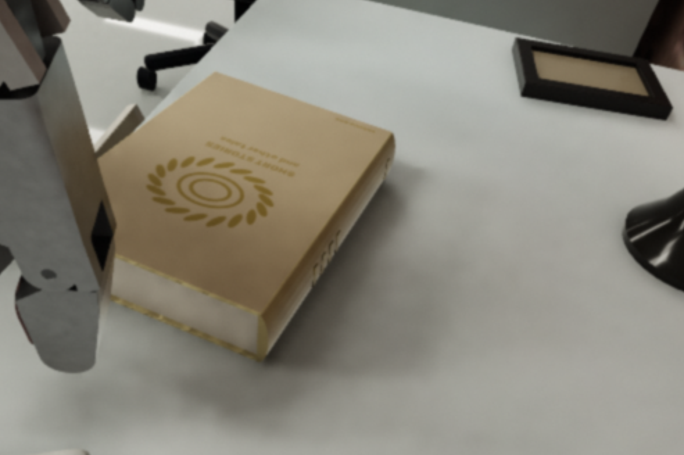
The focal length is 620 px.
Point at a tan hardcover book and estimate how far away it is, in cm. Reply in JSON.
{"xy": [228, 210], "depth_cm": 38.4}
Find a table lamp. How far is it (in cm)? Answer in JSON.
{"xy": [679, 243], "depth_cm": 45.1}
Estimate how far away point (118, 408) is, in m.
0.329
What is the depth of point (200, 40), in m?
2.188
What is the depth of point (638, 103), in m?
0.626
